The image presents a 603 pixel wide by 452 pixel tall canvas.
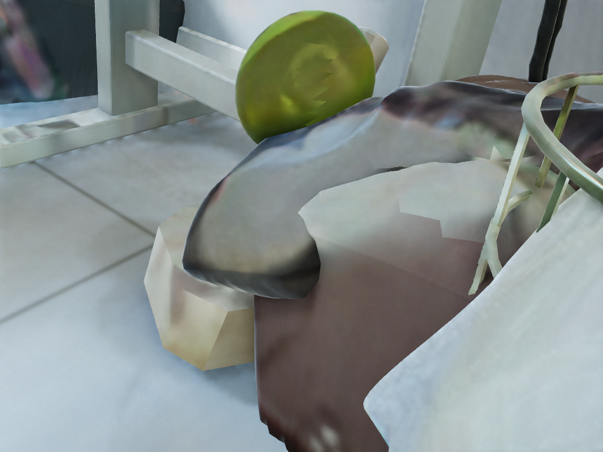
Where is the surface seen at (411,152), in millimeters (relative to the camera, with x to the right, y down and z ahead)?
(53, -36, 284)

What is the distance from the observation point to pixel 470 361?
143mm

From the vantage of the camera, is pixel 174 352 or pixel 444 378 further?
pixel 174 352

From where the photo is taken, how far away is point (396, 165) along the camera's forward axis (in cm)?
28.5

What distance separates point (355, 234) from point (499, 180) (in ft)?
0.225

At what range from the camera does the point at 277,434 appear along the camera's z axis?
1.257ft

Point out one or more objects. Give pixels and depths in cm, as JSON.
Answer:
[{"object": "black power cord", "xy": [535, 71], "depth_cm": 37.5}, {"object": "green ball", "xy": [340, 72], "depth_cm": 31.0}]

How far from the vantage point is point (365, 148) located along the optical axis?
0.290 meters

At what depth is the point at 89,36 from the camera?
0.768m

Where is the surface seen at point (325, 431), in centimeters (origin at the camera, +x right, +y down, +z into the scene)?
(1.4, 11.8, 33.8)

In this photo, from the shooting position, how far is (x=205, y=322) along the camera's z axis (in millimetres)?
367

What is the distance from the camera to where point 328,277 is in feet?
0.962

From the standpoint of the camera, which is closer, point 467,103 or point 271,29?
point 467,103

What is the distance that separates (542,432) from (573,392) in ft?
0.033

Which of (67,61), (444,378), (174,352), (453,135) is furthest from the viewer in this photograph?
(67,61)

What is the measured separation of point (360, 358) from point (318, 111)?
0.131m

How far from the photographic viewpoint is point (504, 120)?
278 millimetres

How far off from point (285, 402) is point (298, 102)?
0.180m
